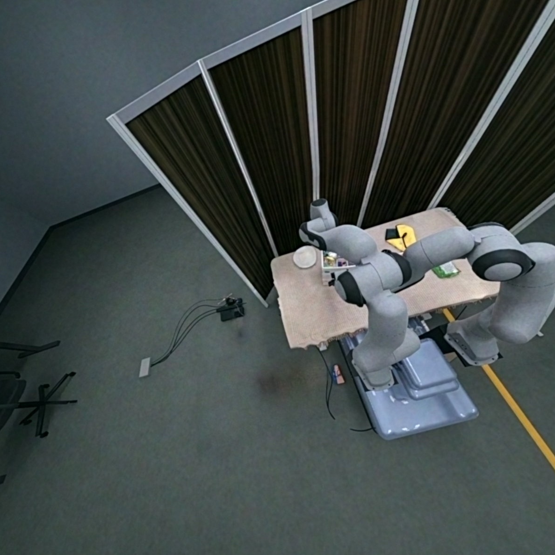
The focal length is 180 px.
<question>Say the depth of the spot at pixel (520, 17).</question>
<answer>67.9 cm</answer>
<question>How much distance separates the camera from the white round plate near (299, 258)?</question>
<answer>140.5 cm</answer>
<question>How far is the spot at pixel (359, 124) located from the white round plate near (299, 258)?</question>
<answer>92.1 cm</answer>
